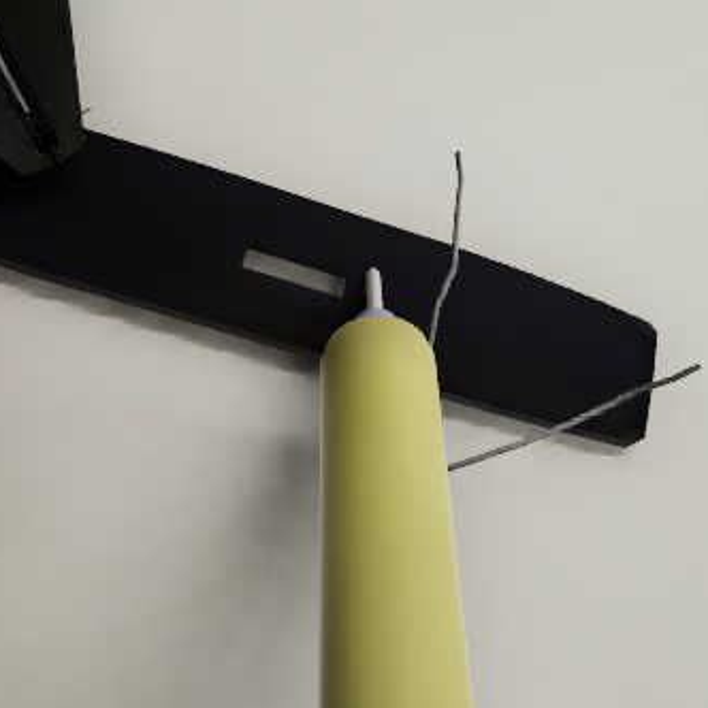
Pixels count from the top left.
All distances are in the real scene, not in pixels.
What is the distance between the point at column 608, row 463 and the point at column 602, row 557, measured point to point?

1.2 cm.

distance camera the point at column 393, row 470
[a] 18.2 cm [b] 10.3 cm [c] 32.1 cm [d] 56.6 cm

b

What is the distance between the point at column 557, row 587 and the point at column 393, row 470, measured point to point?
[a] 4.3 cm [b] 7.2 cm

a

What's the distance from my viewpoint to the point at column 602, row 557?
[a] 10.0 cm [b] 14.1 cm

b

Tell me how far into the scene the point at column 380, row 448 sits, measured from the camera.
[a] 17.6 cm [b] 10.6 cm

b

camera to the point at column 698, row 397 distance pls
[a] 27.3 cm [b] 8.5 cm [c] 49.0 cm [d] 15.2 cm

d

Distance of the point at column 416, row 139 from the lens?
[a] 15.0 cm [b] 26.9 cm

a

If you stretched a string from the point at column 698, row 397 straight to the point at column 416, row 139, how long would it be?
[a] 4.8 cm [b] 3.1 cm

a

